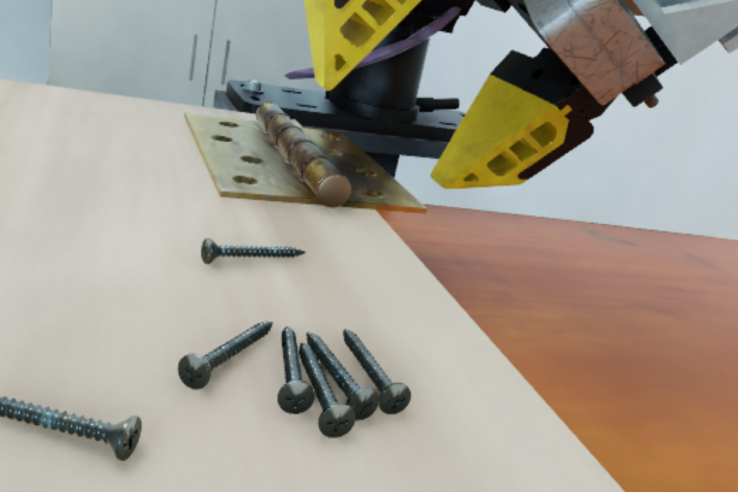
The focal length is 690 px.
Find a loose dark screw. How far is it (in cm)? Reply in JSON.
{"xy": [213, 248], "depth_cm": 17.7}
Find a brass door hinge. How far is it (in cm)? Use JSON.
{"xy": [257, 156], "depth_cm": 27.2}
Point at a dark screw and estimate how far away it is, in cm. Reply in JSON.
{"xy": [123, 435], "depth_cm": 10.6}
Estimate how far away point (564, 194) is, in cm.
156.2
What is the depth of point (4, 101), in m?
0.273
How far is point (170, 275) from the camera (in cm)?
16.9
